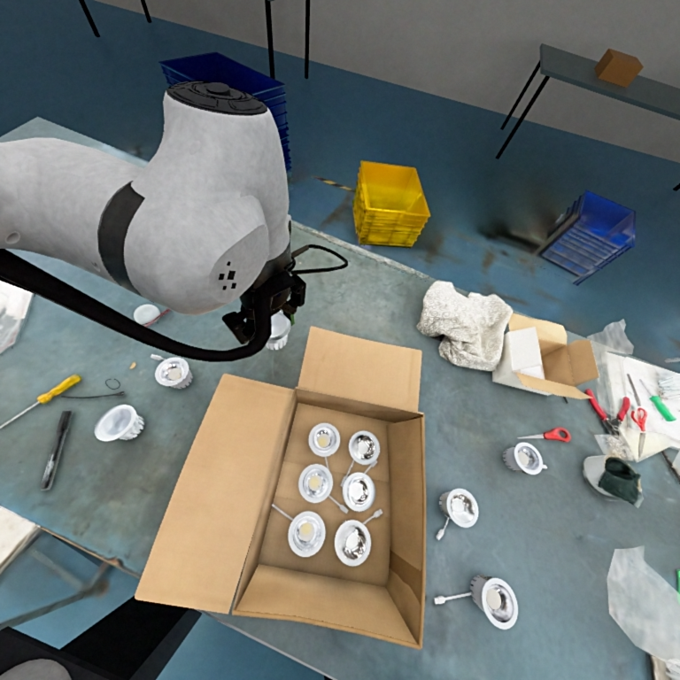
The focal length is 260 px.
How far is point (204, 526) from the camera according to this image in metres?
0.380

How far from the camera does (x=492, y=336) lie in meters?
0.728

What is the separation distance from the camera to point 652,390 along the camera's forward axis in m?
0.764

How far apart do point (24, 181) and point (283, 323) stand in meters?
0.345

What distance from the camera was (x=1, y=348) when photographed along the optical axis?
57.9cm

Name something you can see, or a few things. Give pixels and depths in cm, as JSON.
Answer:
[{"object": "patterned cloth", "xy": [459, 328], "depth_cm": 70.0}, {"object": "translucent plastic bag", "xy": [645, 594], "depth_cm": 52.1}, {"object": "cup", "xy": [609, 468], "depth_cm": 59.3}, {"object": "white led fixture", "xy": [310, 478], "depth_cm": 51.3}, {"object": "small carton", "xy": [527, 337], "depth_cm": 66.8}]

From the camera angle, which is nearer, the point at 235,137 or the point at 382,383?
the point at 235,137

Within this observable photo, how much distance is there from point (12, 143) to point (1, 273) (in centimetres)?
9.2

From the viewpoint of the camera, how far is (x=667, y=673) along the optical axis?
47.2cm

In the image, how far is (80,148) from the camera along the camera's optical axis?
0.188m

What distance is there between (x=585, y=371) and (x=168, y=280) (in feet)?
2.837

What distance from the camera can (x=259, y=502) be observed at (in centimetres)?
40.5

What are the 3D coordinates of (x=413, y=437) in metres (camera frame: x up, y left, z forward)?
(-0.194, -0.147, 0.511)

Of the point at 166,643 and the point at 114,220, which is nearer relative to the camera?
the point at 114,220

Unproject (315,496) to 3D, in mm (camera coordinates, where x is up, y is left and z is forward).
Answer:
(-298, 46, 492)

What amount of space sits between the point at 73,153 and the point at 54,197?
0.038 metres

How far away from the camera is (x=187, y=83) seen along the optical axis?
0.601 feet

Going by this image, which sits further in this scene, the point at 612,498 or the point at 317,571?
the point at 612,498
